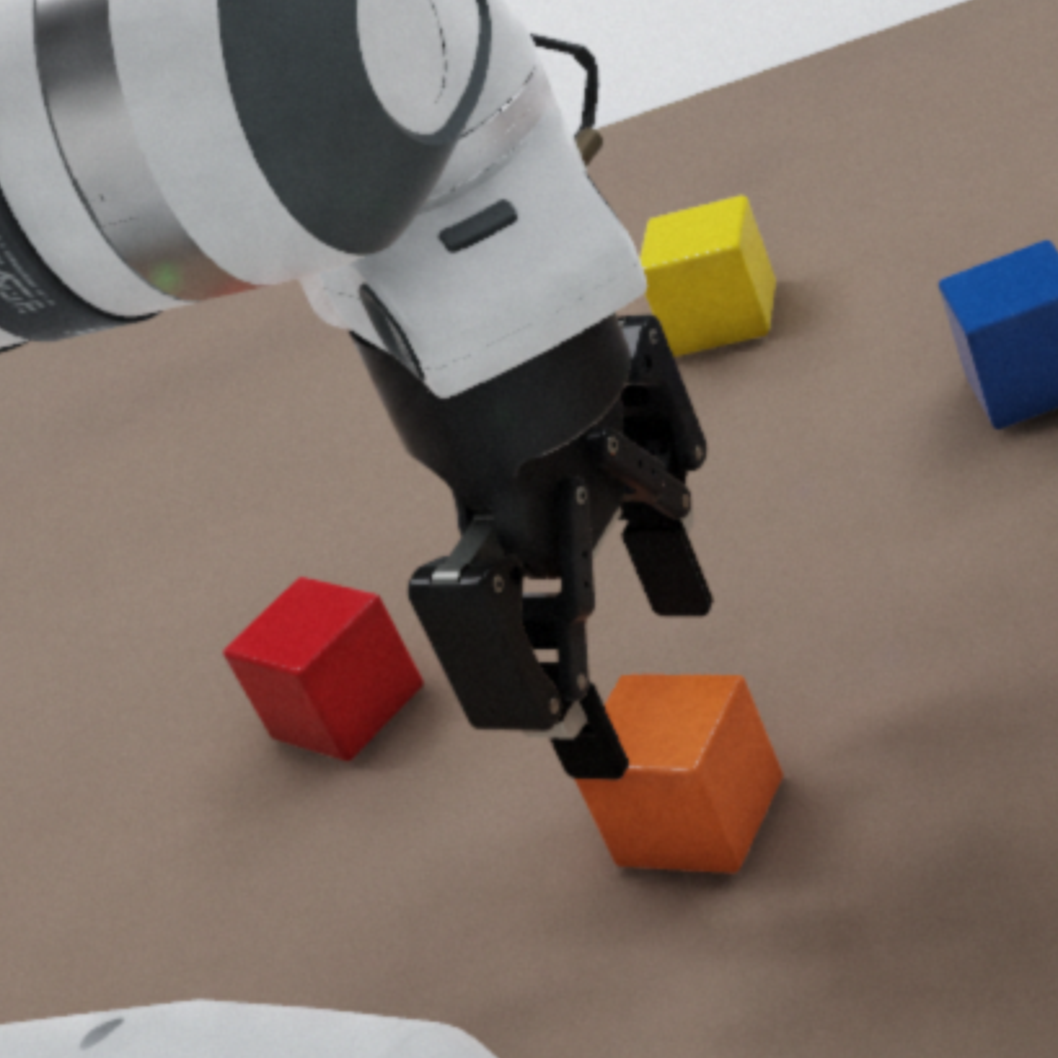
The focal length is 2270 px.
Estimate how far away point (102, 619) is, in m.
1.044
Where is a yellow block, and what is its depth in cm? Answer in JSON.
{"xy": [723, 293], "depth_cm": 102.2}
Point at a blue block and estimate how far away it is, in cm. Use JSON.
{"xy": [1015, 378], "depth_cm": 89.9}
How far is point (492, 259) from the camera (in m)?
0.586
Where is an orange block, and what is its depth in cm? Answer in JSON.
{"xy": [702, 810], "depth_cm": 74.7}
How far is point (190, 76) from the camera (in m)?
0.487
